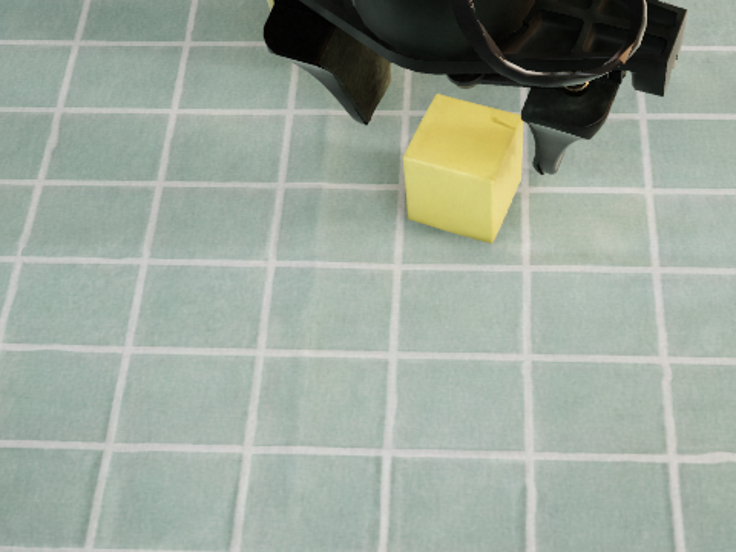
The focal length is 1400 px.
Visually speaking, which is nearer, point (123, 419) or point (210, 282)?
point (123, 419)

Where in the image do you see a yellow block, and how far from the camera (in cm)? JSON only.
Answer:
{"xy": [465, 190], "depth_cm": 50.0}

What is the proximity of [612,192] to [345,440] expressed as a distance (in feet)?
0.479

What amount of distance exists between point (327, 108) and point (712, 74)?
0.157 meters

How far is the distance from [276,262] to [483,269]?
7.6cm

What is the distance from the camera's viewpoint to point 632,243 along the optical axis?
51.5 cm

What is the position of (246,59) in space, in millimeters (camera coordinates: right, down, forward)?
(-51, -90, 585)

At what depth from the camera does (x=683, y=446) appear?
1.514ft

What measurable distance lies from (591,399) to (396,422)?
6.7 centimetres

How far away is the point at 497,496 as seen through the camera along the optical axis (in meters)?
0.454

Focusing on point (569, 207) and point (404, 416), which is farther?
point (569, 207)

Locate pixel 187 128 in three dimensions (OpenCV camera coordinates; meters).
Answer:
(-0.072, -0.059, 0.562)

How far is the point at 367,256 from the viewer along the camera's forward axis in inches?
20.36

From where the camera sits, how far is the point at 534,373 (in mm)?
482

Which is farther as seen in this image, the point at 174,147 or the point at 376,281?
the point at 174,147

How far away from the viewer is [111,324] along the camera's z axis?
1.656 feet

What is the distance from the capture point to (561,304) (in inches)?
19.65

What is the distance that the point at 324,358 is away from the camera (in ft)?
1.611
